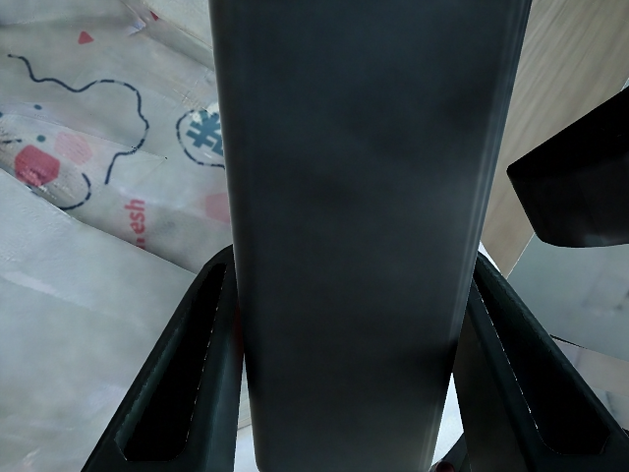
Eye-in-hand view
Query: The point at (367, 439) vs the point at (281, 155), which is nearer the lens?
Result: point at (281, 155)
Query: Need to know if the point at (203, 1) is further from the camera than the point at (61, 206). (yes/no)
Result: No
Query: Can you tell how far the point at (317, 92) is from the camera, in centimeters? Just the number.
Result: 6.9
Query: For this image, determine the depth of the point at (555, 408). (in centimeters) Just the number.
Result: 8.5
Query: I'd like the distance from the camera to the point at (272, 211). (in centimeters) Just the number.
Result: 7.9
